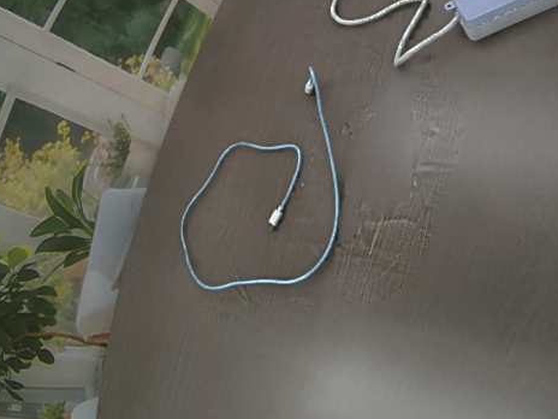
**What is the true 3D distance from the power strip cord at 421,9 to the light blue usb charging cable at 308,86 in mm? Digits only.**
164

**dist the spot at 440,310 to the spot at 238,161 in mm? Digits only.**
327

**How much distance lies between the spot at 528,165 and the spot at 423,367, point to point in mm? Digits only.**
191

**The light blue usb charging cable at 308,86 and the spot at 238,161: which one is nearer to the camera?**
light blue usb charging cable at 308,86

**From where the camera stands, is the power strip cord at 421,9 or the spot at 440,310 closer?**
spot at 440,310

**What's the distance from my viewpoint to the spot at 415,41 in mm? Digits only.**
376

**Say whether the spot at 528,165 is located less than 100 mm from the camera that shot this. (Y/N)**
N

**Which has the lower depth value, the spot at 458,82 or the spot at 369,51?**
spot at 458,82

